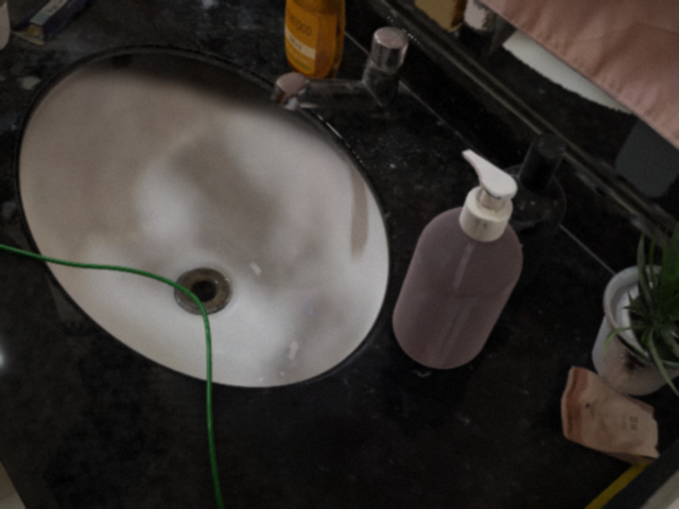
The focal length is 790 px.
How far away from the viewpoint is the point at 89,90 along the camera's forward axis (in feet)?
2.60

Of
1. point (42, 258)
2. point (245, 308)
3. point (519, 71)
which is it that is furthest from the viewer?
point (245, 308)

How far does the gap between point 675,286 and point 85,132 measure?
0.58m

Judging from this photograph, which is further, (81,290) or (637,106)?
(81,290)

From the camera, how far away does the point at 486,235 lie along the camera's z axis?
49.2 cm

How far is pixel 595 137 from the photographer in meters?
0.64

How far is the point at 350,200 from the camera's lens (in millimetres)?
750

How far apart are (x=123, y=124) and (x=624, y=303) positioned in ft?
1.75

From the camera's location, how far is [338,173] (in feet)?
2.48

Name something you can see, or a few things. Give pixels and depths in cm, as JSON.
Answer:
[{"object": "green cord", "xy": [22, 251], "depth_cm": 61.6}, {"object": "tan sachet", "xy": [623, 423], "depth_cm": 57.0}, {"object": "chrome tap", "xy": [368, 90], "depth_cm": 72.4}, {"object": "pump soap bottle", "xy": [479, 279], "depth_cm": 50.2}, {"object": "potted green plant", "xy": [648, 299], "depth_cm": 55.2}]

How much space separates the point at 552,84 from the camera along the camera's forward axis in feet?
2.13

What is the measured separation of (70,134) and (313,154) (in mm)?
245

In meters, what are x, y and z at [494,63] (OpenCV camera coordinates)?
(0.137, -0.168, 0.693)

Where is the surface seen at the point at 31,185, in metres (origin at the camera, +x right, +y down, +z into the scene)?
(-0.282, -0.064, 0.721)

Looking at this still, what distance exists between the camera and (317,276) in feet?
2.57

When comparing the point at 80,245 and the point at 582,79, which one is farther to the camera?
the point at 80,245

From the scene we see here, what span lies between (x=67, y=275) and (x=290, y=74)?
0.901 feet

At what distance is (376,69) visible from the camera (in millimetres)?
712
